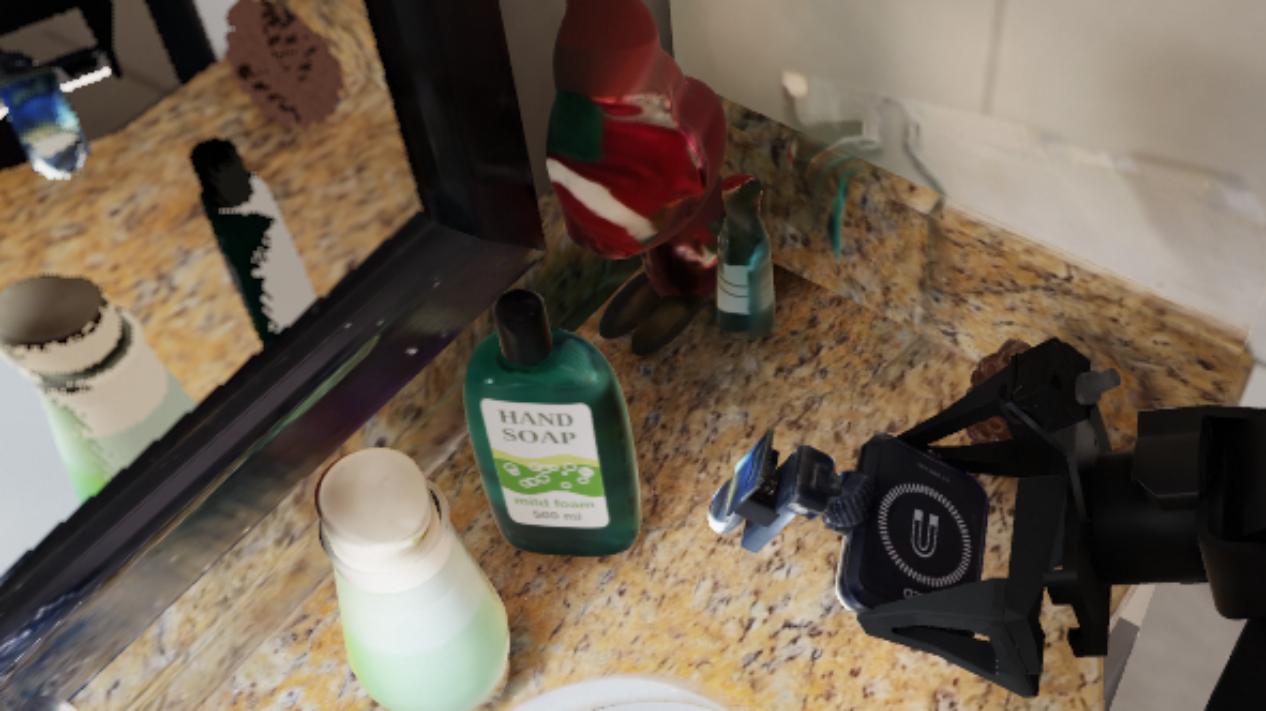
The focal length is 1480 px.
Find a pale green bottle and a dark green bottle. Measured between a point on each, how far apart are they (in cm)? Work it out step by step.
Pale green bottle: pixel (429, 692), depth ≈ 70.0 cm
Dark green bottle: pixel (566, 405), depth ≈ 70.0 cm
Offset in the image plane ≈ 15.0 cm
Depth offset = 70.0 - 70.0 = 0.0 cm
Distance = √(offset in the image plane² + depth offset²) = √(15.0² + 0.0²) = 15.0 cm
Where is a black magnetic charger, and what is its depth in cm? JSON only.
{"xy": [905, 530], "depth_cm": 65.9}
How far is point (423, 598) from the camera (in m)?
0.657
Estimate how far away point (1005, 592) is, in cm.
58.9
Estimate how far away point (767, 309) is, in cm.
88.6
